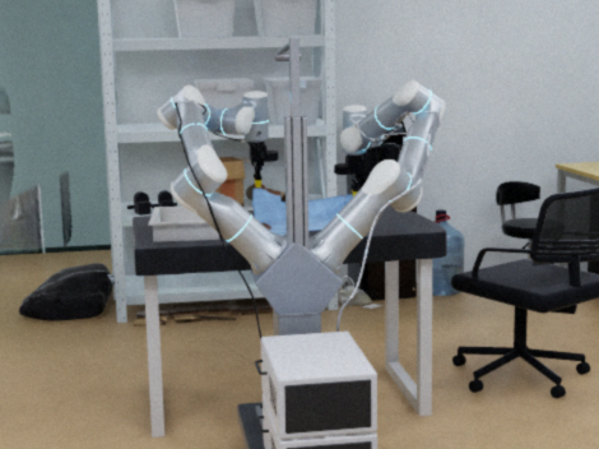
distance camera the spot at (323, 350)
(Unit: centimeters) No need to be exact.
327 centimeters

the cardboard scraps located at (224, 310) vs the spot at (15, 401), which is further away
the cardboard scraps located at (224, 310)

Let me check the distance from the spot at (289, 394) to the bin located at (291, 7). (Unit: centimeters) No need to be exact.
293 centimeters

